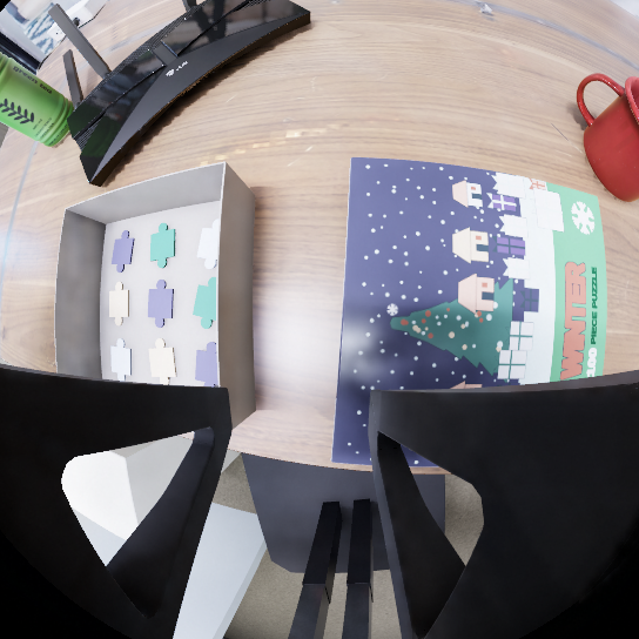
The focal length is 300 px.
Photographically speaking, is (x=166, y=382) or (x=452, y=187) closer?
(x=452, y=187)

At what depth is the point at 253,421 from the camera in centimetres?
20.1

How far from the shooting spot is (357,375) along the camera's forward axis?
0.138 m

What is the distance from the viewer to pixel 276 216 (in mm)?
199

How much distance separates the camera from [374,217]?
0.137 m

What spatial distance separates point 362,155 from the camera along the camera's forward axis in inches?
7.52

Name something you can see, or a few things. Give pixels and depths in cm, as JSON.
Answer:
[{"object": "black wireless router", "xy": [116, 107], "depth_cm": 19.4}, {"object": "green bottle", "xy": [35, 122], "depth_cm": 18.9}, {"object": "red cup", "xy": [616, 147], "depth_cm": 12.2}]

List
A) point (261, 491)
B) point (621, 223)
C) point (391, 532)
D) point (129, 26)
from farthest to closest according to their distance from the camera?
point (261, 491)
point (129, 26)
point (621, 223)
point (391, 532)

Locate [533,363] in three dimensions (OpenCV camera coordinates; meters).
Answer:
(0.108, 0.023, 0.125)

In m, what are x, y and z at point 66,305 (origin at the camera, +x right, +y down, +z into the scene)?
(-0.201, -0.008, 0.182)

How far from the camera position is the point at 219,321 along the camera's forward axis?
15.0 cm

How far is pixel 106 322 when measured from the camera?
8.64 inches

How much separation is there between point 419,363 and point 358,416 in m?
0.038

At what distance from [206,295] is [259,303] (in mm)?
39

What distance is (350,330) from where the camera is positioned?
0.454 ft

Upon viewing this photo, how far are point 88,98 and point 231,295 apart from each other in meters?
0.303

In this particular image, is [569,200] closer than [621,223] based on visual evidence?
Yes

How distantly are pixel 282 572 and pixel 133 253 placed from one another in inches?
61.06
